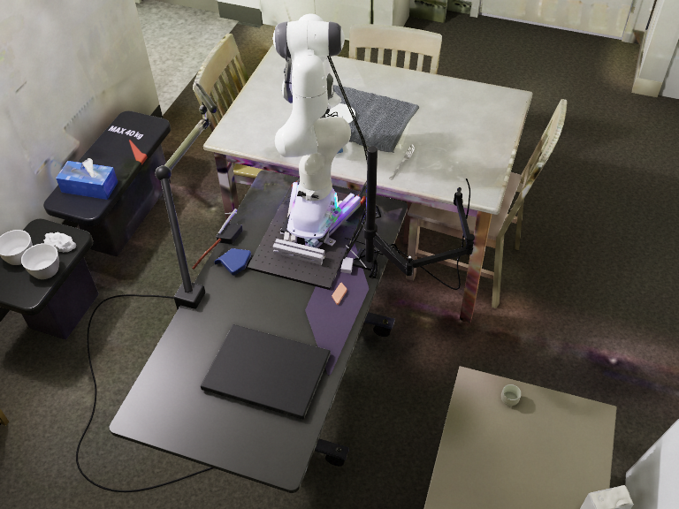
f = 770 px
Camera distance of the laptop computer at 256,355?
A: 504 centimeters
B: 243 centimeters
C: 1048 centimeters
B
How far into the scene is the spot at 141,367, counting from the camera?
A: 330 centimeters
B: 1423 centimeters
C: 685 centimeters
A
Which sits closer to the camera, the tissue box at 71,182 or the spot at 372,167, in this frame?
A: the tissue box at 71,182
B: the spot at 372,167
B
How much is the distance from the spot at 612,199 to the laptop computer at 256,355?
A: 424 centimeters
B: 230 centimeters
B
